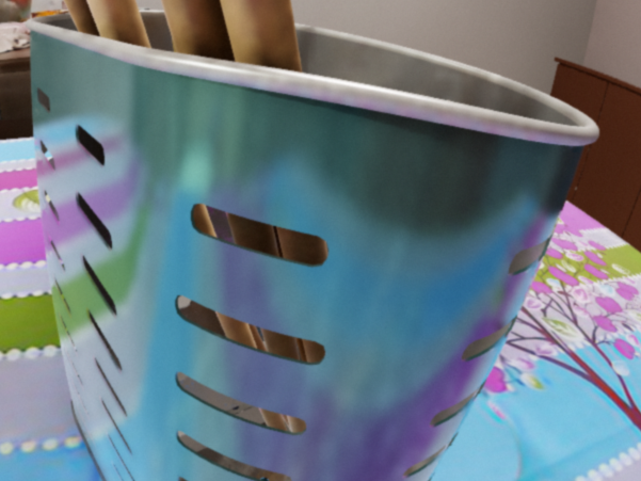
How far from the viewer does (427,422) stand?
66mm

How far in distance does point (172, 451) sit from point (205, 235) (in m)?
0.043

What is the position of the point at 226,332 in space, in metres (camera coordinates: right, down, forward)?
(-0.021, 0.021, 0.110)

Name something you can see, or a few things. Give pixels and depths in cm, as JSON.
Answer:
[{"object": "perforated metal utensil holder", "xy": [401, 358], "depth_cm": 5.7}]

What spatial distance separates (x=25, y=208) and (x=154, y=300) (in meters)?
0.305

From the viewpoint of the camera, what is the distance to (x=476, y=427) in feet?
0.641

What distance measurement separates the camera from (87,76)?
0.066 m

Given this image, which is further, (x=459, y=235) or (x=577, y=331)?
(x=577, y=331)

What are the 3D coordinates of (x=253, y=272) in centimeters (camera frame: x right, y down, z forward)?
(-0.7, 0.3, 5.3)

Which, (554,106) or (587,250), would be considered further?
(587,250)

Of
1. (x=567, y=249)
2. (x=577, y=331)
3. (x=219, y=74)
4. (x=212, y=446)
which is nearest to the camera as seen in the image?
(x=219, y=74)

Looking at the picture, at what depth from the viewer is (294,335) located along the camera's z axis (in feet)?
0.181

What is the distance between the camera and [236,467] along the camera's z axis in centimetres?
15.4

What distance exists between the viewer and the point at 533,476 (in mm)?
174

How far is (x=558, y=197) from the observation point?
56 mm

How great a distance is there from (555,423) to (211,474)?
0.623 feet

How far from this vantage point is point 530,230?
0.180ft

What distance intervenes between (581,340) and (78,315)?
0.909 ft
